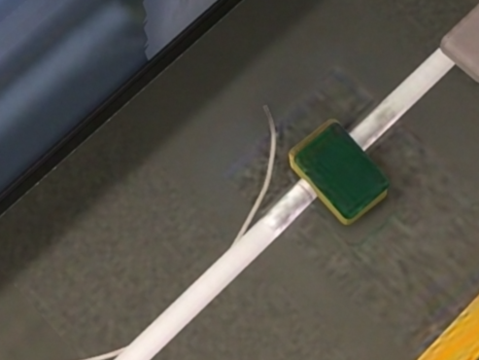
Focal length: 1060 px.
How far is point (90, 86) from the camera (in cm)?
102.8
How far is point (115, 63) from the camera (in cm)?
103.3
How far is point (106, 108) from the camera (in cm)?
107.1
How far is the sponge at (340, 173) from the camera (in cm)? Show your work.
Real size ≈ 10.7 cm
Edge pixels: (307, 136), (370, 208)
Size in pixels = √((370 − 307)² + (208 − 136)²) = 96 px
Distance from the camera = focal length × real size / size in pixels = 1060 × 10.7 / 96 = 118.1 cm
